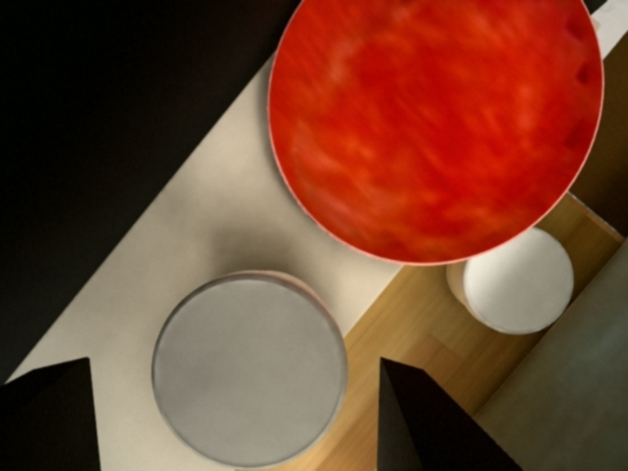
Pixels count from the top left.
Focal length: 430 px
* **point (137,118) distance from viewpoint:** 94 mm
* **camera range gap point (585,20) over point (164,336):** 24 mm
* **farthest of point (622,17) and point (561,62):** Point (622,17)
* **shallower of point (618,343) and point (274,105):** Point (274,105)
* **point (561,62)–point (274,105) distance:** 85 mm
